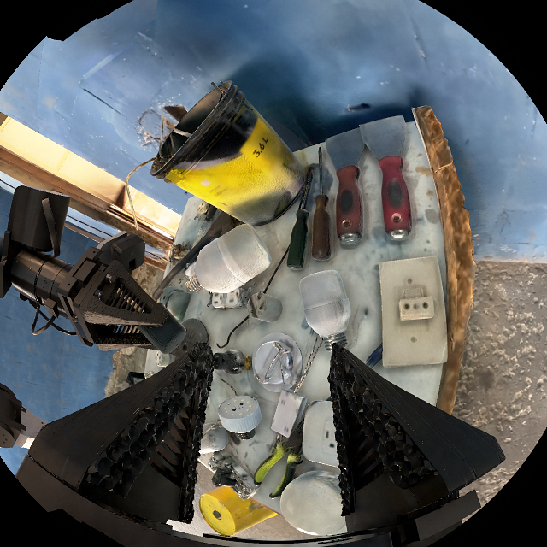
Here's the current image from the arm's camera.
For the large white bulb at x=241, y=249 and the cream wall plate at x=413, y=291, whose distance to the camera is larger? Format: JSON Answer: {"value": "large white bulb"}
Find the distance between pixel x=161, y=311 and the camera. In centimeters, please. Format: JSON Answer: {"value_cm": 20}
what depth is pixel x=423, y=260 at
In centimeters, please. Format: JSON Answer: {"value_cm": 20}
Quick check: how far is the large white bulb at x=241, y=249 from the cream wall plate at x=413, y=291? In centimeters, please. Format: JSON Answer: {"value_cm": 21}
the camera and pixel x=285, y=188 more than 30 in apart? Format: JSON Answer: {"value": false}
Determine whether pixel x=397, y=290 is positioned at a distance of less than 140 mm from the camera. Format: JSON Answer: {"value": false}
